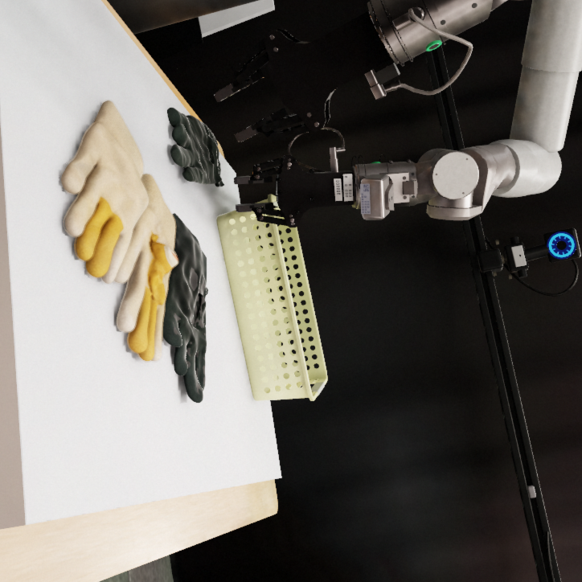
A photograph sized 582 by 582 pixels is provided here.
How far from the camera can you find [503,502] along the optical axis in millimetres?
1764

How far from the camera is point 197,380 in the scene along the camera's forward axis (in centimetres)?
80.1

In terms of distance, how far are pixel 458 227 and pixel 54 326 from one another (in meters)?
1.457

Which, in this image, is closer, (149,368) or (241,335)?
(149,368)

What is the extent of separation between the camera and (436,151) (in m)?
0.992

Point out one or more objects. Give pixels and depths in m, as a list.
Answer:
- green plastic basket (254, 283): 1.224 m

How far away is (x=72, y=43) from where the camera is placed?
0.685m

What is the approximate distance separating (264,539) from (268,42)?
4.733ft

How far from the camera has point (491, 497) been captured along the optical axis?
176.6 centimetres

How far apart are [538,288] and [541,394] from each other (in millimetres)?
243

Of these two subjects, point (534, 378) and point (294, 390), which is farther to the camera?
point (534, 378)

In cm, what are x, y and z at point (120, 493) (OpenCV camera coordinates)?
(-13.0, 15.5, 60.1)

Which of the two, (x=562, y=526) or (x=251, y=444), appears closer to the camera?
(x=251, y=444)

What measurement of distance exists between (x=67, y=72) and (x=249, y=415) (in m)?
0.532

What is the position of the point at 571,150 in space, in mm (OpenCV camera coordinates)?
(668, -334, 1843)

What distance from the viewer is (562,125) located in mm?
1195

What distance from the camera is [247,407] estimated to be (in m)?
1.030

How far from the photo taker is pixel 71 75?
667 millimetres
